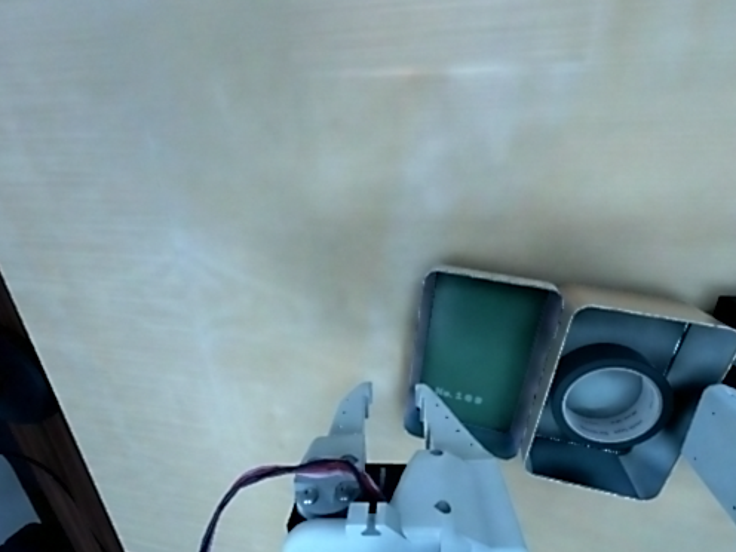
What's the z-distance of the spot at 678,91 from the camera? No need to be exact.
15 cm.
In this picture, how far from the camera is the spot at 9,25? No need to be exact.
25 cm.
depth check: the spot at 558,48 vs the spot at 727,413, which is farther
The spot at 558,48.
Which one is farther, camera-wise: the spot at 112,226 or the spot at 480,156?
The spot at 112,226.
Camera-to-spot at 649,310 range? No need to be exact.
14 cm.
